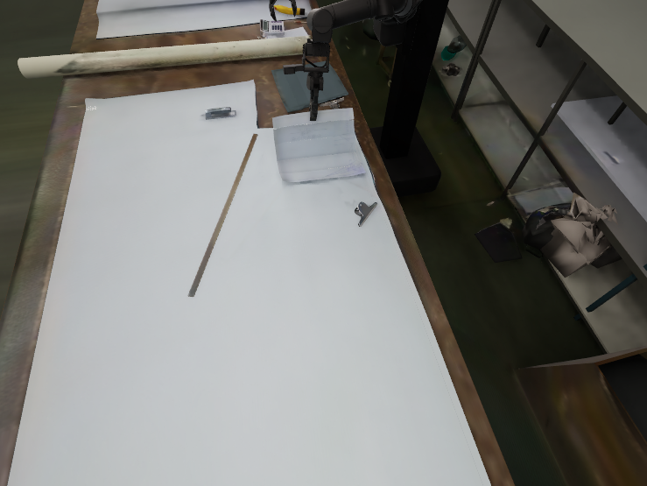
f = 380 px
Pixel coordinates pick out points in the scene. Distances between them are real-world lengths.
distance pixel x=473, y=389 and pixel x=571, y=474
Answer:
1.03 m
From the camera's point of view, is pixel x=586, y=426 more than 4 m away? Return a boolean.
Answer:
false
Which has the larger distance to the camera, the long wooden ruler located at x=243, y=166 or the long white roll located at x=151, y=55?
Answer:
the long white roll
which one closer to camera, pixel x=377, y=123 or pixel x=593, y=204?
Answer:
pixel x=593, y=204
